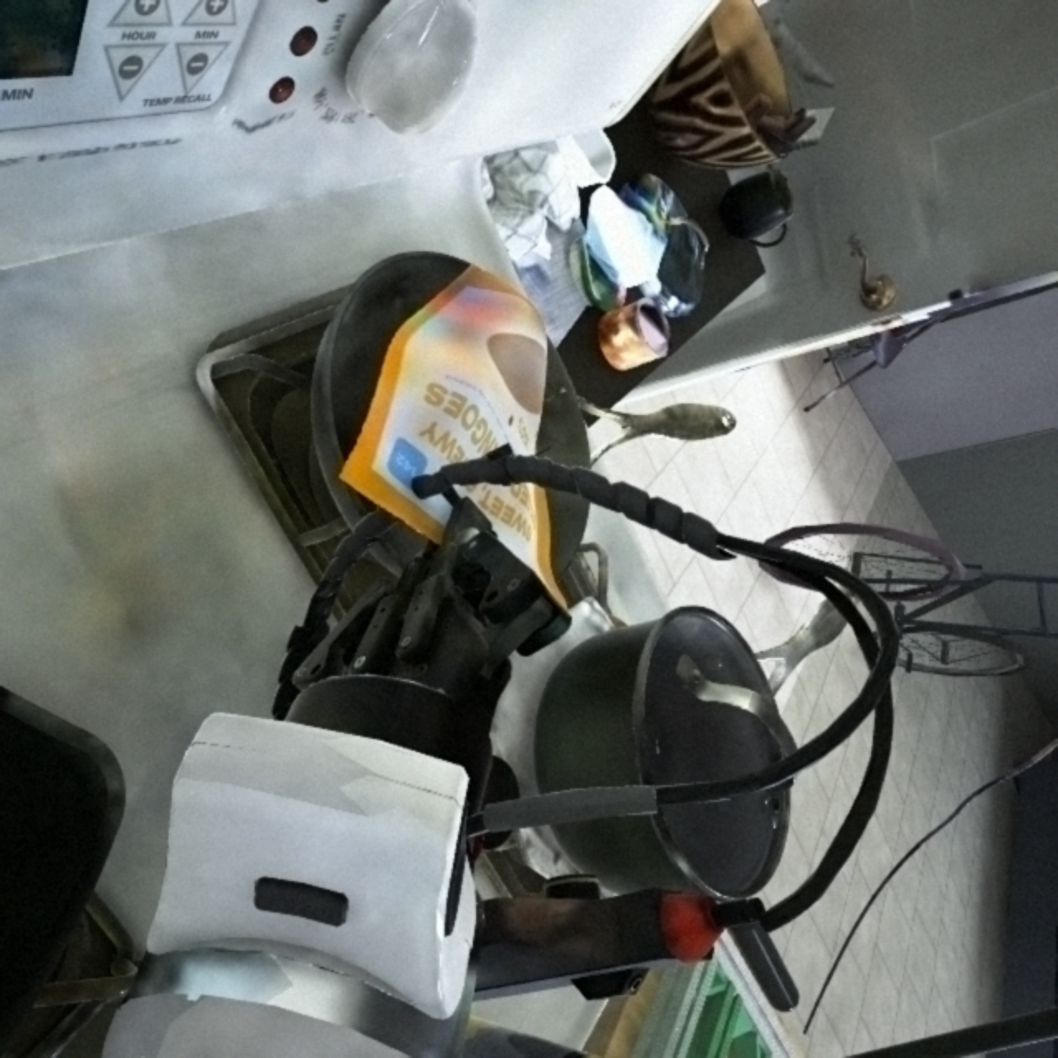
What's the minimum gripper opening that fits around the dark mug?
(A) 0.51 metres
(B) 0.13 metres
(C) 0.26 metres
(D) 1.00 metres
(B)
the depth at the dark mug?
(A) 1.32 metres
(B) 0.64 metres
(A)
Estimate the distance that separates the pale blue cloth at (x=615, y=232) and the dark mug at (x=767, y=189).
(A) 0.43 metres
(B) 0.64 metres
(A)
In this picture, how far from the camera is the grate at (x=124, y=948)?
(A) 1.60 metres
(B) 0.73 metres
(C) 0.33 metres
(C)
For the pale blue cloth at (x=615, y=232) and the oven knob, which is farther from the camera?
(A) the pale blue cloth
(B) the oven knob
(A)
